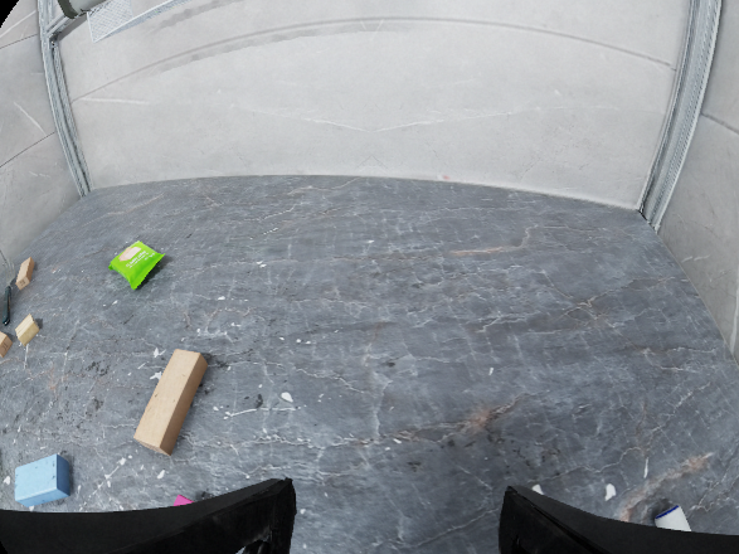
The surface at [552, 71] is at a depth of 33.4 centimetres.
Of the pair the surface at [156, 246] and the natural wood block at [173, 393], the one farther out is the surface at [156, 246].
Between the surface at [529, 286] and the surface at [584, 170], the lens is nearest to the surface at [529, 286].
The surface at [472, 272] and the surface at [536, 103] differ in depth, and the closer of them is the surface at [472, 272].
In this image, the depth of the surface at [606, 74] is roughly 30.8 centimetres.
